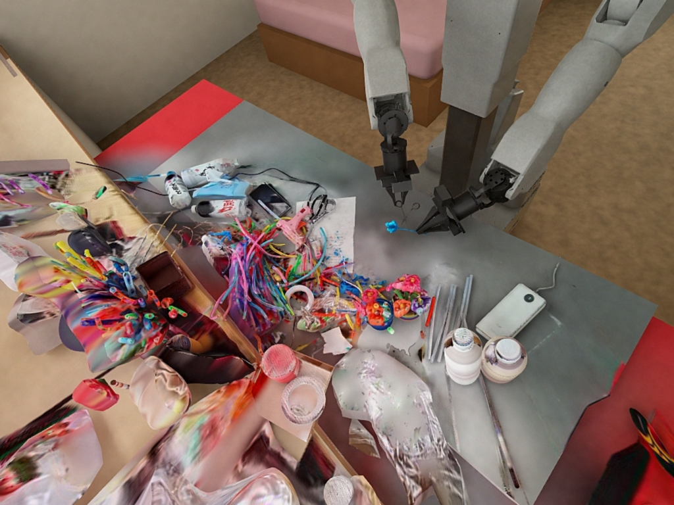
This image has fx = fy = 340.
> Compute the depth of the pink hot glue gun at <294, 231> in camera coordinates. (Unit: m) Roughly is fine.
0.97 m.
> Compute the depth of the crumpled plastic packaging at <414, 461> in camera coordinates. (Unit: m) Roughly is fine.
0.62 m.
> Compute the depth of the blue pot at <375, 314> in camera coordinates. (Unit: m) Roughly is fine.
0.71 m.
